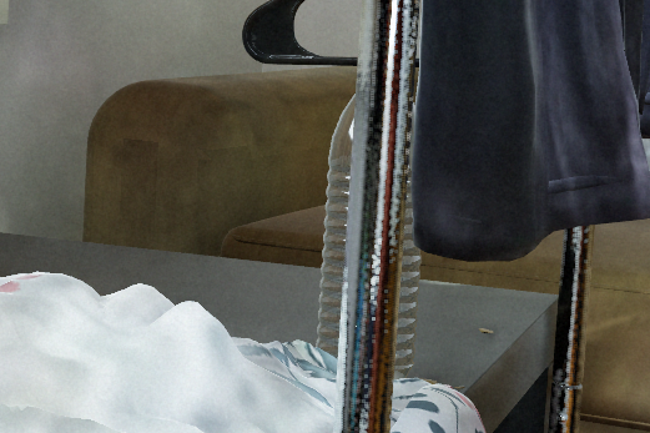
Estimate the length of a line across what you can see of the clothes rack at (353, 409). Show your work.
Actual size ≈ 2.3 cm
Edge pixels: (355, 90), (412, 94)
Apparent size = √((412 − 355)² + (94 − 90)²) = 57 px
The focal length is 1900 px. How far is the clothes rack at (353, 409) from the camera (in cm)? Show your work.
Distance from the camera = focal length × actual size / apparent size = 1900 × 2.3 / 57 = 76.7 cm
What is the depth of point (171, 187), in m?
1.875
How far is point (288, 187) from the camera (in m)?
2.001
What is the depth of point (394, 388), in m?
1.107
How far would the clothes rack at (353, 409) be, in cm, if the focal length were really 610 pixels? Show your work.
Distance from the camera = focal length × actual size / apparent size = 610 × 2.3 / 57 = 24.6 cm
